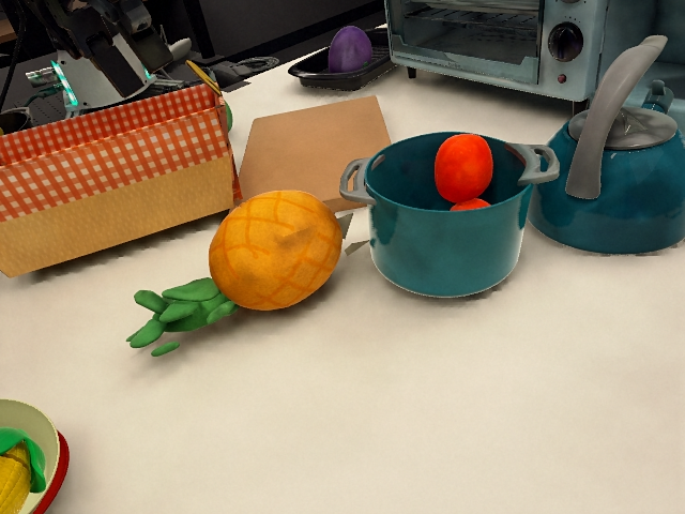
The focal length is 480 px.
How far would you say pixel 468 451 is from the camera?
0.850ft

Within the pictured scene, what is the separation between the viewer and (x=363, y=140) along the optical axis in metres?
0.546

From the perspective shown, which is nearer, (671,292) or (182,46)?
(671,292)

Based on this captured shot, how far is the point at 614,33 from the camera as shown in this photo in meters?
0.470

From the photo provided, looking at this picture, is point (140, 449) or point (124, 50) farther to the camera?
point (124, 50)

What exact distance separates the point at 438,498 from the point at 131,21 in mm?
348

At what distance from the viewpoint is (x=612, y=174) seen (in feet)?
1.102

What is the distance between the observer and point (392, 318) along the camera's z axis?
1.135 feet

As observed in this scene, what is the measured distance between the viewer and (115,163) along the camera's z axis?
0.415m

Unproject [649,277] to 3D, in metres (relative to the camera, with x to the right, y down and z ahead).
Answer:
(0.214, 0.015, 0.335)

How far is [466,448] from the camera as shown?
26.1 cm

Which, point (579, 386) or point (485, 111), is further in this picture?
point (485, 111)

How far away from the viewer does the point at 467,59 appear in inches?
23.17

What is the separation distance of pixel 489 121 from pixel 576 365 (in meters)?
0.363

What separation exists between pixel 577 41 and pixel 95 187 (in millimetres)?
470

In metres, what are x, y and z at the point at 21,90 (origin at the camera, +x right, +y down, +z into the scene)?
(-0.895, -0.465, 1.341)

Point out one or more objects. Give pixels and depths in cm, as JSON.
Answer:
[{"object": "red checkered basket", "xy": [138, 167], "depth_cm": 42.4}, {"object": "orange toy fruit", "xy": [270, 236], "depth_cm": 32.5}, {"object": "round red-orange toy fruit", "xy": [467, 177], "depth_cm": 34.1}, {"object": "teal pot", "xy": [401, 207], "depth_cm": 30.6}, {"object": "purple egg-shaped toy", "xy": [356, 54], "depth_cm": 70.6}]

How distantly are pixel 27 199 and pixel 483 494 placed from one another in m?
0.414
